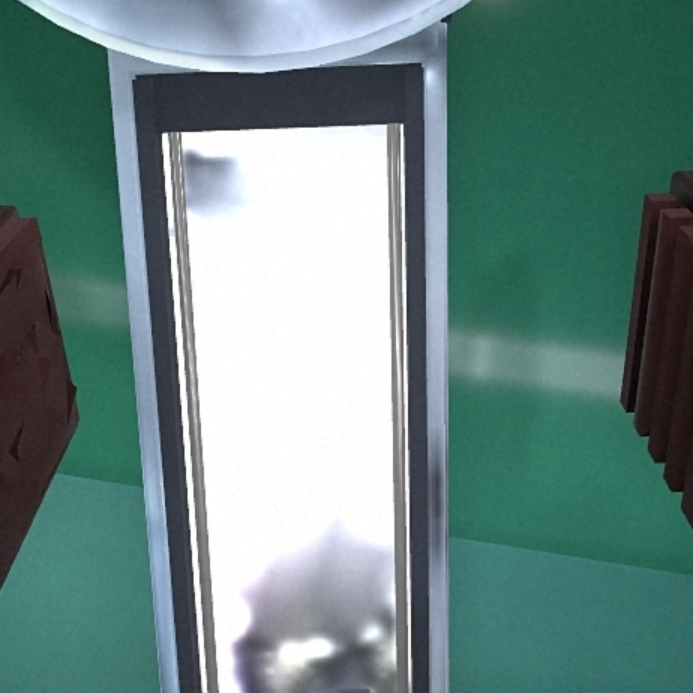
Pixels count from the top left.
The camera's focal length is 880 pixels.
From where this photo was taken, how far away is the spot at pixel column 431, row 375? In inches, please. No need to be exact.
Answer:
3 in
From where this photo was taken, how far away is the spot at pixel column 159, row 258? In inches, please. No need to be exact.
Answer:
3 in
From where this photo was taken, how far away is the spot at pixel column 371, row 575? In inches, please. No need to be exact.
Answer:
4 in
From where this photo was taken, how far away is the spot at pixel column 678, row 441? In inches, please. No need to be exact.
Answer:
3 in
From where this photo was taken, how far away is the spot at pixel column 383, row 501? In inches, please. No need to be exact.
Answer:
3 in
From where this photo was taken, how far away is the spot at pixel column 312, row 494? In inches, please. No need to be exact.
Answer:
3 in
